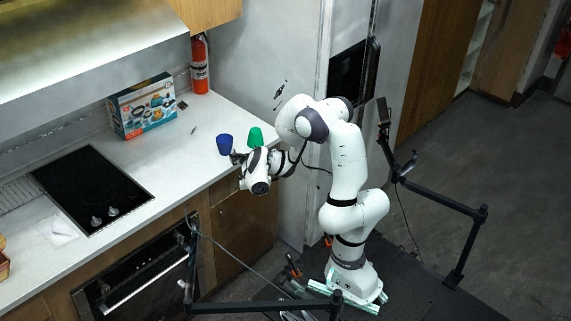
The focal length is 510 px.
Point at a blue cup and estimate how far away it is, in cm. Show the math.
Location: (226, 140)
Edges: (224, 133), (224, 156)
Apparent span = 156 - 133 = 23 px
Physical span: about 10.4 cm
Depth = focal length * physical span / apparent span = 510 * 10.4 / 23 = 230.6 cm
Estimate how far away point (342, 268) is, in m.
1.794
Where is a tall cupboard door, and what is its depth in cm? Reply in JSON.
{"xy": [442, 19], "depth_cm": 324.9}
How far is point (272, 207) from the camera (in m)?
2.713
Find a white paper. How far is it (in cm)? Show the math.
Location: (59, 237)
Edges: (47, 240), (65, 222)
Apparent span = sqrt((65 - 47)^2 + (240 - 222)^2) = 25 px
Physical span: about 9.0 cm
Depth = focal length * physical span / apparent span = 510 * 9.0 / 25 = 183.6 cm
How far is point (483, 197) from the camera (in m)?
3.400
